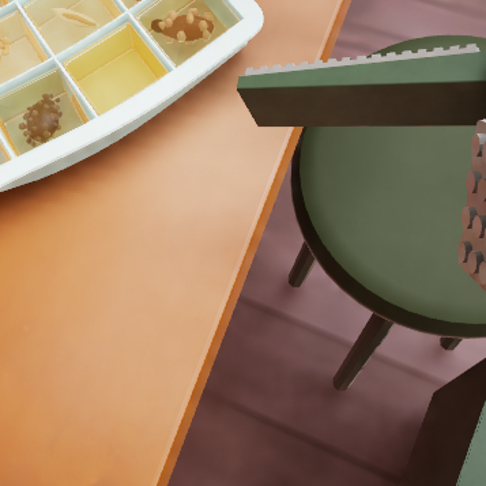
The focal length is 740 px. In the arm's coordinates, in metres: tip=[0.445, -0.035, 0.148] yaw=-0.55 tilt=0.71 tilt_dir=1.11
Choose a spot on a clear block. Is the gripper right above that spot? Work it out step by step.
Clear block: pixel (188, 29)
Where the gripper would land: (202, 365)
Offset right in the image ≈ -0.001 m
Offset up in the image ≈ 0.127 m
Image right, in the arm's axes = (cos(yaw), sin(yaw)) = (cos(-0.55), sin(-0.55)) = (0.853, -0.523)
Image up, in the arm's axes = (-sin(yaw), cos(yaw)) = (0.523, 0.853)
Move = offset right × image right + offset up × image up = -0.001 × (0.853, -0.523) + 0.127 × (0.523, 0.853) = (0.066, 0.109) m
Goal = tip + move = (0.445, -0.035) + (0.066, 0.109) = (0.511, 0.074) m
Distance to move = √(0.066² + 0.109²) = 0.127 m
Lined up (within 0.02 m)? 0.127 ≥ 0.02, so no
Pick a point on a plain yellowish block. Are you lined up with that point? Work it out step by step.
Plain yellowish block: pixel (123, 64)
Where the gripper would land: (202, 365)
Offset right in the image ≈ -0.026 m
Offset up in the image ≈ 0.114 m
Image right, in the arm's axes = (cos(yaw), sin(yaw)) = (cos(-0.55), sin(-0.55)) = (0.853, -0.523)
Image up, in the arm's axes = (-sin(yaw), cos(yaw)) = (0.523, 0.853)
Move = offset right × image right + offset up × image up = -0.026 × (0.853, -0.523) + 0.114 × (0.523, 0.853) = (0.037, 0.111) m
Goal = tip + move = (0.445, -0.035) + (0.037, 0.111) = (0.482, 0.076) m
Distance to move = √(0.037² + 0.111²) = 0.117 m
Lined up (within 0.02 m)? 0.117 ≥ 0.02, so no
